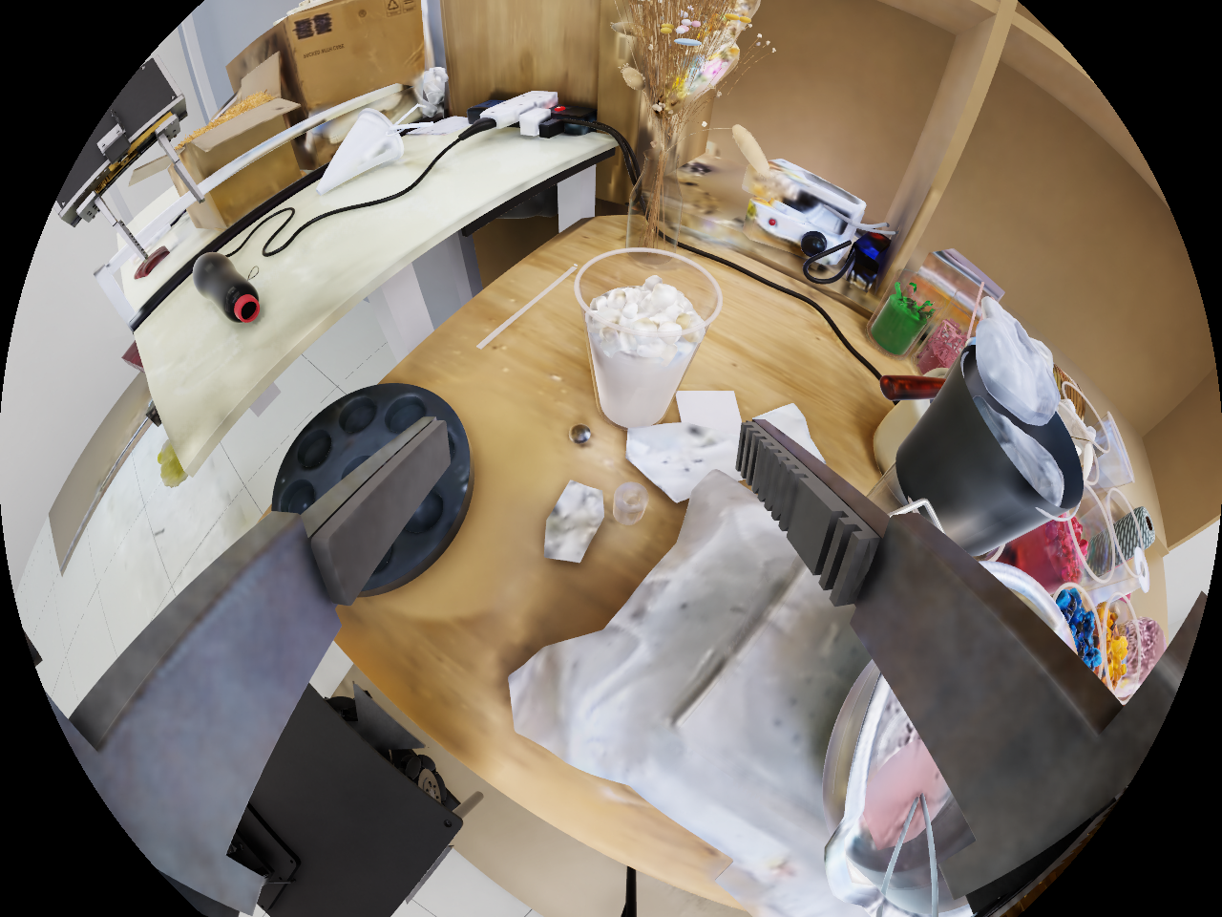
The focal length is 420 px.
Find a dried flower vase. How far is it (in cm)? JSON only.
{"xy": [706, 64], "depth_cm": 24.9}
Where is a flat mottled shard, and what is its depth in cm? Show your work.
Location: (570, 522)
Opposite edges: (551, 512), (594, 534)
Size in the image = √((594 − 551)² + (534 − 512)²) = 48 px
Real size ≈ 3.5 cm
Distance from the camera = focal length × real size / size in the image = 420 × 3.5 / 48 = 30.6 cm
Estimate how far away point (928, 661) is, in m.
0.036
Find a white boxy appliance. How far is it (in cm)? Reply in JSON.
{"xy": [805, 240], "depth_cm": 43.2}
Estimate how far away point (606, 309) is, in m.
0.256
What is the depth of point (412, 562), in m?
0.261
